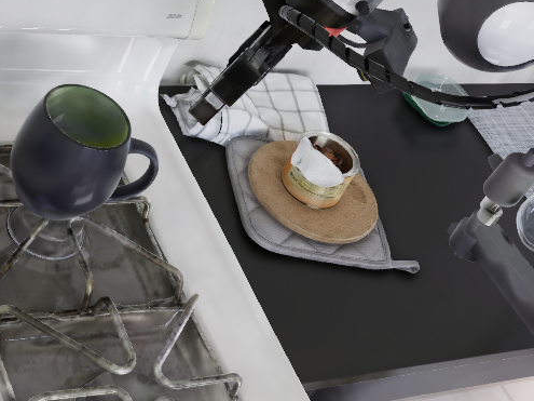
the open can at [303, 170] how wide 0.08 m
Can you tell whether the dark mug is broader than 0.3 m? No
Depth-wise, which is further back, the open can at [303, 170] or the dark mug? The open can
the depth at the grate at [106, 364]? 1.16 m
